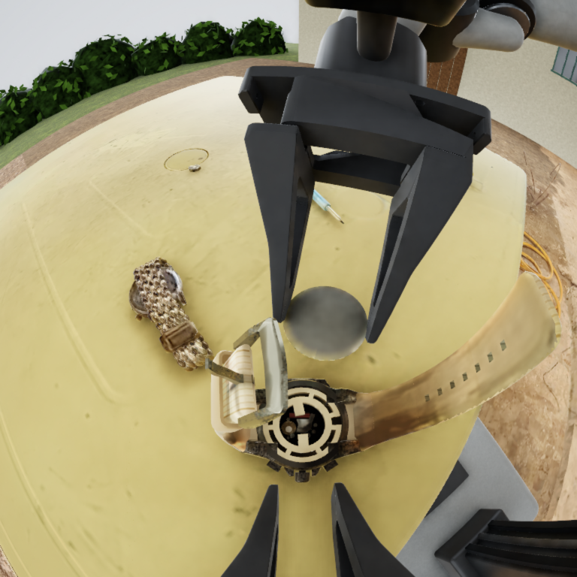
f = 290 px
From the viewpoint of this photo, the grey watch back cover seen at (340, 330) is 12.5 centimeters away.
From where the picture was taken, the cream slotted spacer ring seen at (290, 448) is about 11.2 centimeters away.
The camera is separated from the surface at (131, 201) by 23.9 centimeters.
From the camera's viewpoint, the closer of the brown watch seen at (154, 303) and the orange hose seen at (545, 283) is the brown watch.
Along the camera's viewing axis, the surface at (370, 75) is 8.4 centimeters out.
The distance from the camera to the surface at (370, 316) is 12.4 centimeters.
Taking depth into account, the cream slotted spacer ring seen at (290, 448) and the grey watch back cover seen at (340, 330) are 5.7 centimeters apart.
